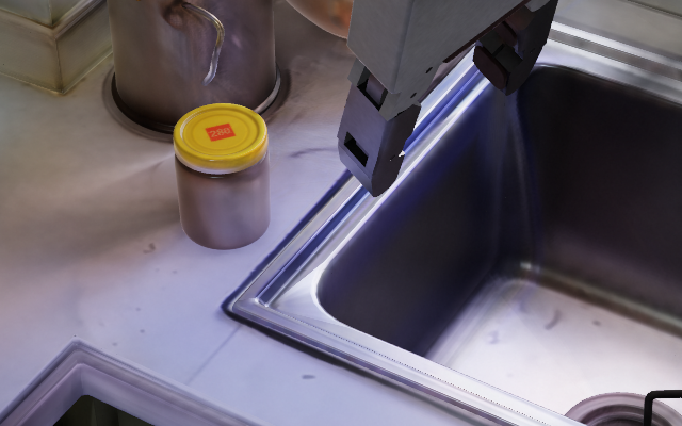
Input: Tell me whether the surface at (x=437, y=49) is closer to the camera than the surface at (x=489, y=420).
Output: yep
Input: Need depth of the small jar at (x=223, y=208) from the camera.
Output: 1.22 m
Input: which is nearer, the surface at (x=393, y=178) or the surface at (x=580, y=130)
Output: the surface at (x=393, y=178)
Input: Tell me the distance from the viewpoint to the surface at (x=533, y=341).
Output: 1.49 m
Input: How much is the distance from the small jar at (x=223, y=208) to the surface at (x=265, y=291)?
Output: 0.07 m
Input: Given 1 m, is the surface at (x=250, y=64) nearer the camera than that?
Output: nope
